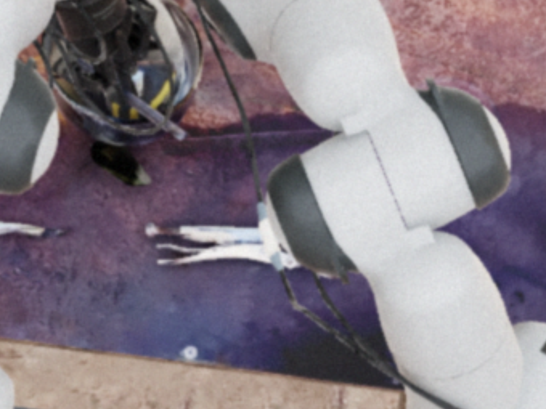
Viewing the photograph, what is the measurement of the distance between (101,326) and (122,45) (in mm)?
320

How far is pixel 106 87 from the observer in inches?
107.01

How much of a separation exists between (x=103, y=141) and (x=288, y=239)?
699mm

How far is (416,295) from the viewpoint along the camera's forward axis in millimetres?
2124

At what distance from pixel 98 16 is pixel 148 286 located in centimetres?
33.8

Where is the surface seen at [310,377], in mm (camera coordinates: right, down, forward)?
(42, 194, 2751)

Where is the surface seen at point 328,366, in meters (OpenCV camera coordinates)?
(0.062, 0.181, 2.758)

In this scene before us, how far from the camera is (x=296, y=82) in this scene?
85.01 inches

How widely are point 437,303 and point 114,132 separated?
741 mm

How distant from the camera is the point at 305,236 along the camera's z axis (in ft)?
7.01

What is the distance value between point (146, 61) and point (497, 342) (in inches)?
30.66

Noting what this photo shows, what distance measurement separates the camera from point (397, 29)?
2.93 m

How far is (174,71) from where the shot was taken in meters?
2.83

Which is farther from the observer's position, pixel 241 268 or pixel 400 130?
pixel 241 268

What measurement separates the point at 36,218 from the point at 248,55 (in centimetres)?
60.0

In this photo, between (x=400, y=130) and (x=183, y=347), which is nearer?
(x=400, y=130)

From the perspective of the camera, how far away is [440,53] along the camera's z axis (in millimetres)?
2923

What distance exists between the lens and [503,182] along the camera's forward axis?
2.15 metres

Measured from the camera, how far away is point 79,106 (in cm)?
273.9

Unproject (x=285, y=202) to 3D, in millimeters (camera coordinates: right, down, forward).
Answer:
(10, -1, 2138)
